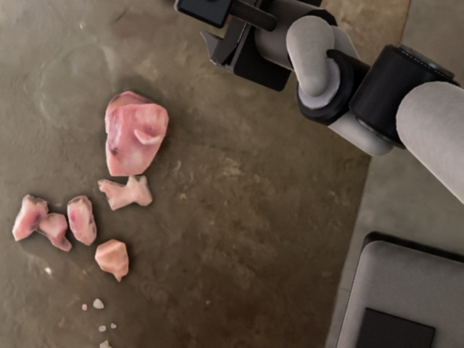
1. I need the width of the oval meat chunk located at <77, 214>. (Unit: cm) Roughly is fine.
3 centimetres
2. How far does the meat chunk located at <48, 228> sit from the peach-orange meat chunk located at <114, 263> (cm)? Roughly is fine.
10 centimetres
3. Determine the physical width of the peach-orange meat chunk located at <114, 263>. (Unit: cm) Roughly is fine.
5 centimetres
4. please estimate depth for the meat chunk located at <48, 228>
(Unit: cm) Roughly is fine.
91 centimetres
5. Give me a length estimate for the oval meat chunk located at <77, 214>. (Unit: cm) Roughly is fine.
6 centimetres
